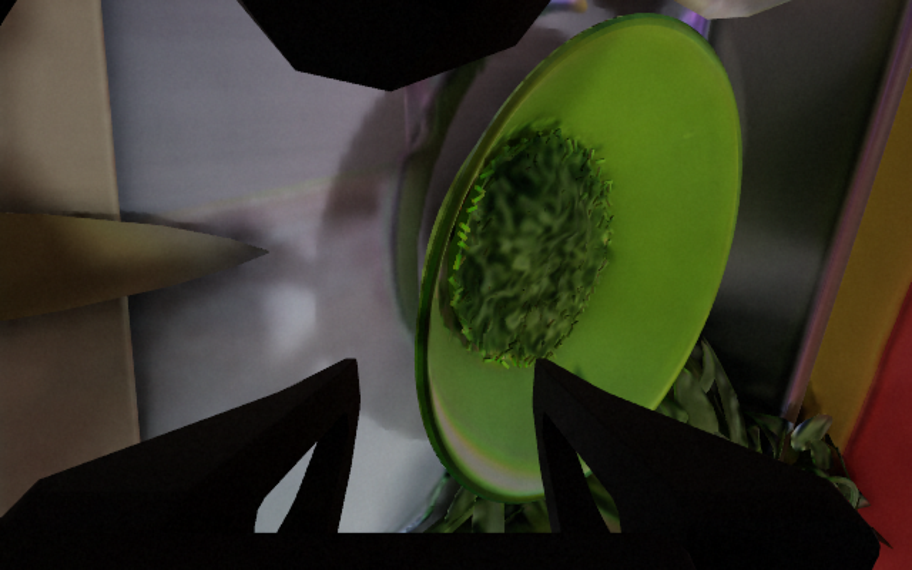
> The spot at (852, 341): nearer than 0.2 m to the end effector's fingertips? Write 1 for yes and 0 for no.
0
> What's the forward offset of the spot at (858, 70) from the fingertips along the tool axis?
About 0.142 m along the axis.
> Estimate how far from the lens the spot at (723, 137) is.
I'd estimate 0.214 m.
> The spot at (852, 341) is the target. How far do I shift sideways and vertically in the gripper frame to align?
Move the gripper 0.236 m to the right and 0.077 m down.
